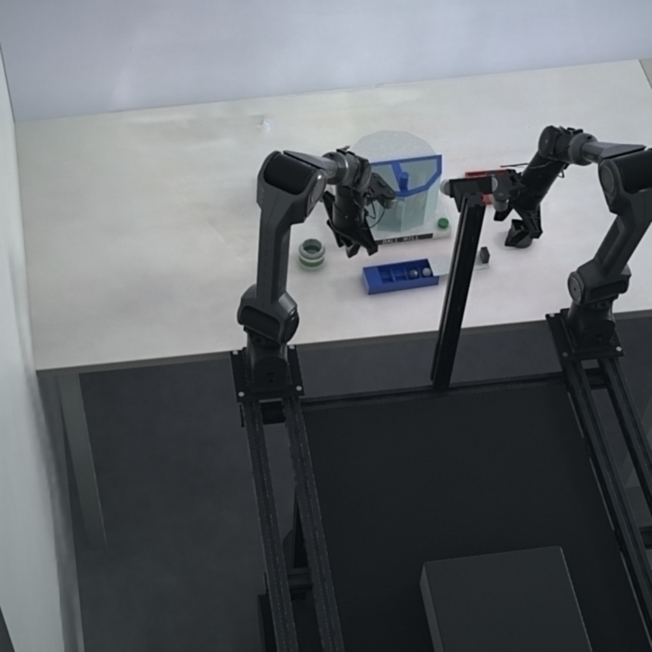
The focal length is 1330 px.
Estimate depth: the jar at (306, 258). Tell me briefly.
Answer: The jar at (306, 258) sits about 8.5 feet away.
From where this photo was taken, how far away is the spot at pixel (450, 438)? Tell me briefly.
Answer: Close to 7.8 feet.
Depth estimate for the spot at pixel (403, 435), please. Tell me briefly.
Answer: It's 7.8 feet away.
Please tell me the depth of the spot at pixel (74, 392) as seen from the camera. Tell me briefly.
Answer: I'd say 8.4 feet.
What's the distance to the spot at pixel (287, 336) from the camera position? Tell me briefly.
Answer: It's 7.5 feet away.
Determine whether the spot at pixel (0, 297) or the spot at pixel (493, 414) is closer to the camera. Tell me briefly.
Answer: The spot at pixel (0, 297) is nearer.
